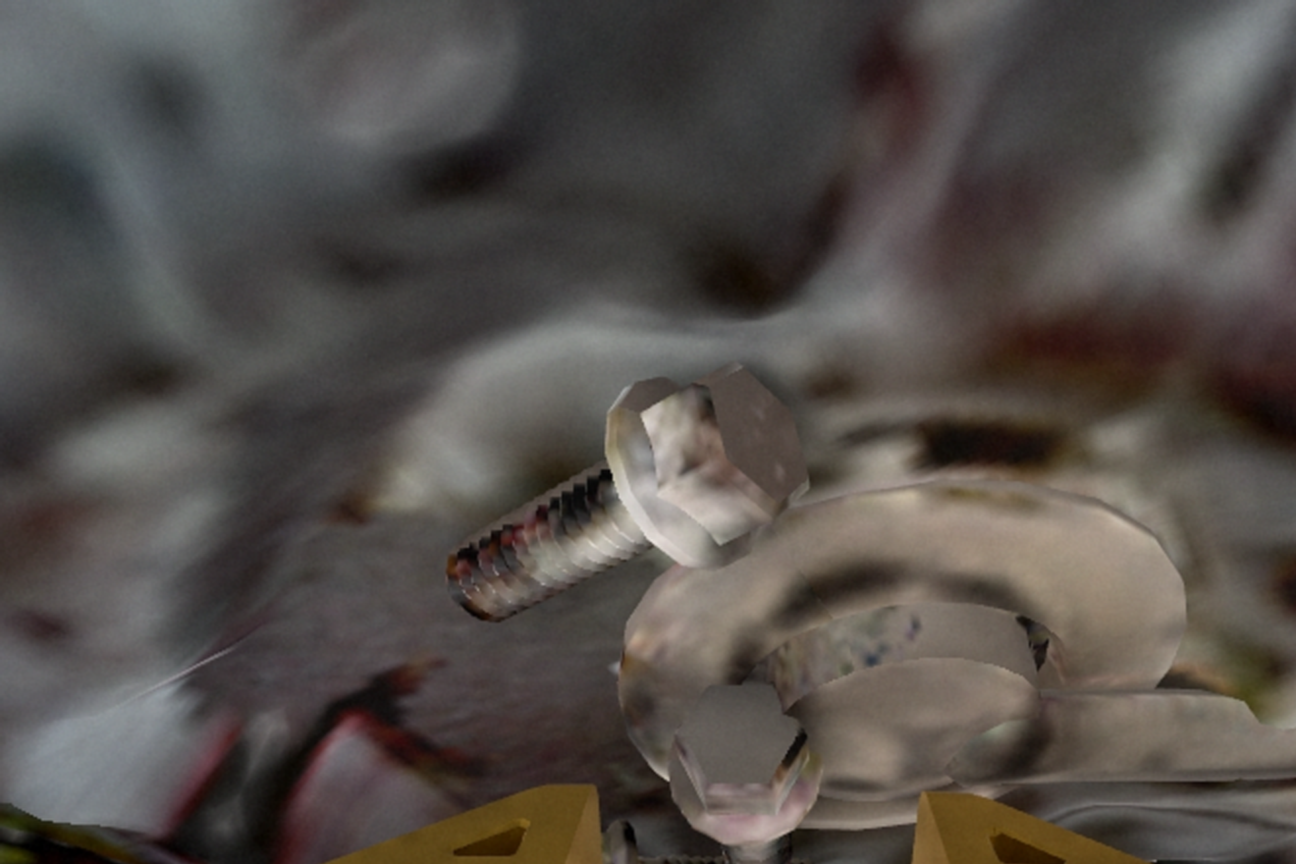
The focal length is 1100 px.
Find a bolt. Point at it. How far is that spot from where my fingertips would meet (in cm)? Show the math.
Where the fingertips would meet: pixel (758, 823), depth ~ 9.4 cm
Bolt: pixel (725, 743), depth ~ 9.1 cm
Forward = object depth - fingertip depth = 9.1 - 9.4 = -0.3 cm
Right of the fingertips ~ -0.3 cm
Down from the fingertips ~ -0.8 cm
Total distance = sqrt(forward**2 + right**2 + down**2) = sqrt((-0.3)**2 + (-0.3)**2 + (-0.8)**2) = 0.9 cm
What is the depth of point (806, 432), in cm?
7.9
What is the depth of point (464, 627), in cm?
9.5
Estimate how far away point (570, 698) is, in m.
0.102
